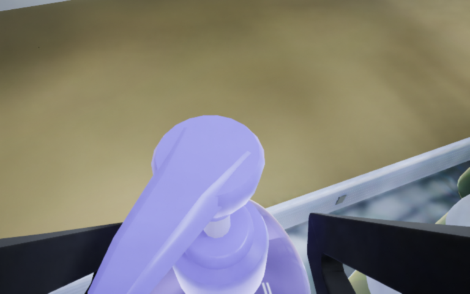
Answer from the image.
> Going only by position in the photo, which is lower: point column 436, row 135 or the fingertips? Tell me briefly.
The fingertips are lower in the photo.
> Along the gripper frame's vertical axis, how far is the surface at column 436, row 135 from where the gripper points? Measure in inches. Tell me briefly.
0.2in up relative to the gripper axis.
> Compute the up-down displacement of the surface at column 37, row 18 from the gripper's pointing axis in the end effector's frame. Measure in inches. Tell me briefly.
It's 5.3in up.
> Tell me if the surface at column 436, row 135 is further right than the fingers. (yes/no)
yes
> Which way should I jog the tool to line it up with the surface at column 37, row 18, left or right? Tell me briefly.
I'd say left.
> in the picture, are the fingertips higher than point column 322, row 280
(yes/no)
Yes.
